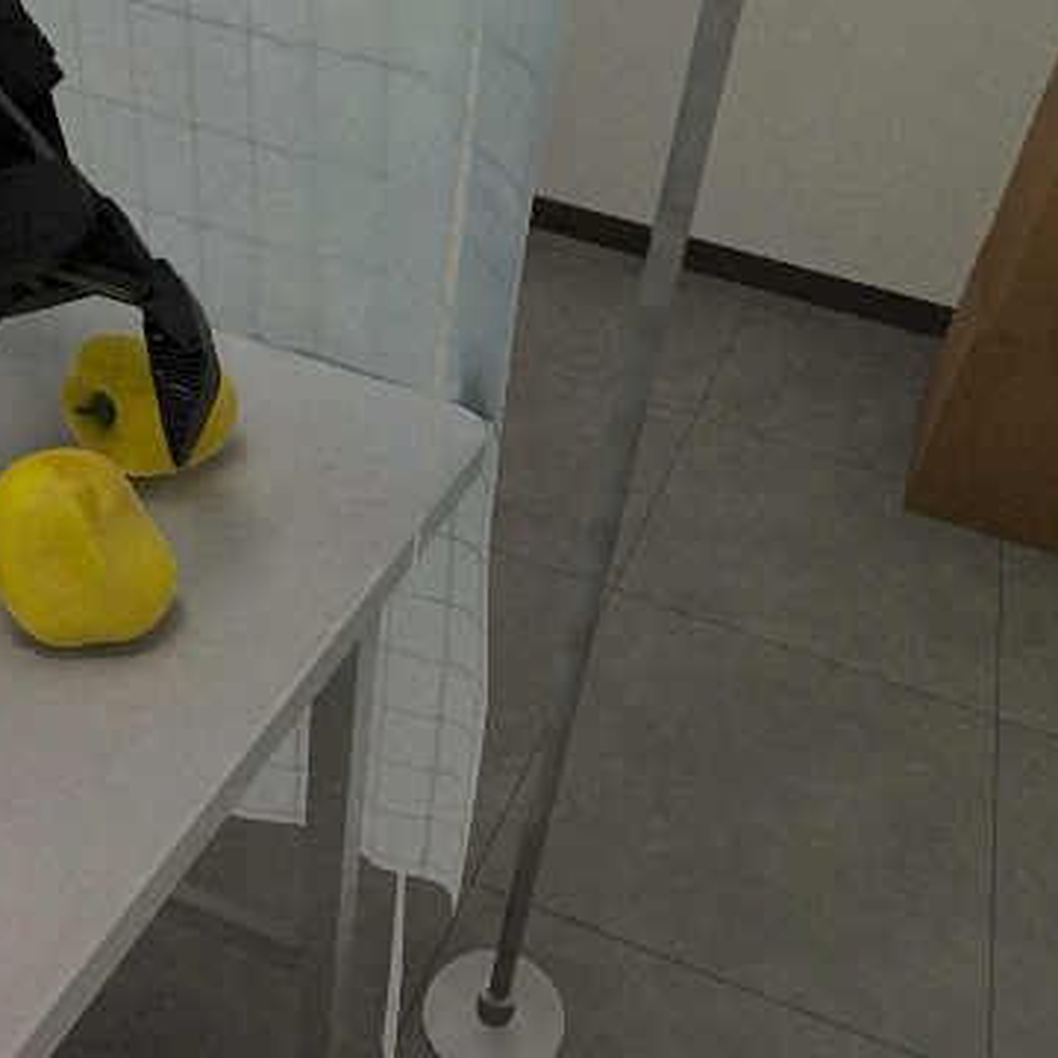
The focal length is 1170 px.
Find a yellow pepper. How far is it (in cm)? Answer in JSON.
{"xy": [63, 530], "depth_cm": 51.7}
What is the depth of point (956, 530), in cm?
210.8
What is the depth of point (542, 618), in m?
1.753
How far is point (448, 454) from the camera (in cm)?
73.3
